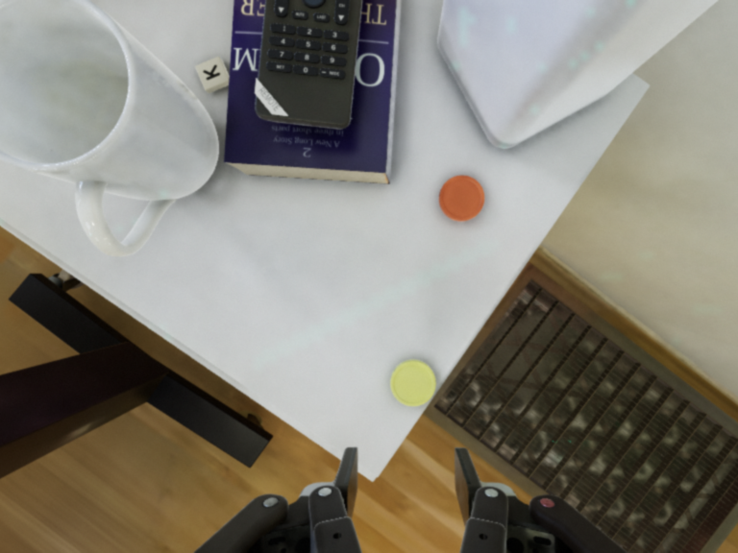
In three-dimensional space, how far apart are the yellow token at column 414, row 372 and the orange-red token at column 466, row 205? In cm, please. Leave out the unit.
=> 13
In three-dimensional space, how far apart are the black remote at column 313, row 66 and pixel column 423, row 116? In cm, please. Leave out the unit.
=> 9
In three-dimensional space, how far apart are pixel column 233, row 74 and the white mug at column 64, row 127? In cm, please. Leave out the unit.
=> 10
In three-dimensional space, how far apart are pixel column 136, row 129 and pixel column 121, row 160? In cm, please. Leave out the unit.
=> 2
In three-dimensional space, how far apart are pixel column 335, row 408 and pixel column 10, row 341? In cm, please. Leave out the unit.
=> 110
quick check: the black remote at column 313, row 66 or the orange-red token at column 466, row 205 closer to cam?
=> black remote
Check the photo: how much farther is pixel column 10, row 341 than pixel column 335, row 408? In cm, please. Leave out the unit.
=> 70
I need to know: is the white mug at column 64, row 127 nearer the camera than pixel column 136, row 129 is? Answer yes or no.
=> no
